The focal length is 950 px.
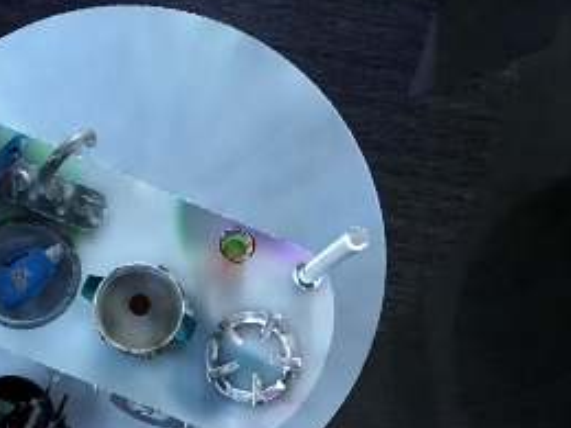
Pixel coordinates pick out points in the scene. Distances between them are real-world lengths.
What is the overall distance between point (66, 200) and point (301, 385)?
43.4 centimetres

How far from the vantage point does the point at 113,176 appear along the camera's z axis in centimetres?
139.1

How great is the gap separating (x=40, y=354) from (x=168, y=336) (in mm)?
188

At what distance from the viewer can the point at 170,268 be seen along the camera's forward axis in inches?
54.28

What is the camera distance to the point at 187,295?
1.375 meters

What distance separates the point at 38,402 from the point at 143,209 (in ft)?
1.132

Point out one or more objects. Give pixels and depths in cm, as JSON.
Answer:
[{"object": "white pot", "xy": [106, 290], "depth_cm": 132.8}]

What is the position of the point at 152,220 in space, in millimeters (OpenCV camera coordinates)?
(-195, 9, 1388)

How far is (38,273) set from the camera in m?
1.346

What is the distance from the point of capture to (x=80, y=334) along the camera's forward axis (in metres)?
1.343

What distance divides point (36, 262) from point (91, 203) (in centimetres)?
12.7

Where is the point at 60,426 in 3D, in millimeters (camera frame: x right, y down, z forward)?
(-343, 325, 1405)

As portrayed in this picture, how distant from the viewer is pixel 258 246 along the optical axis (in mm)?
1403

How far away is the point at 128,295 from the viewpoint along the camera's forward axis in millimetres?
1335

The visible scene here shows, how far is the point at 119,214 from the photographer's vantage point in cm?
138.3
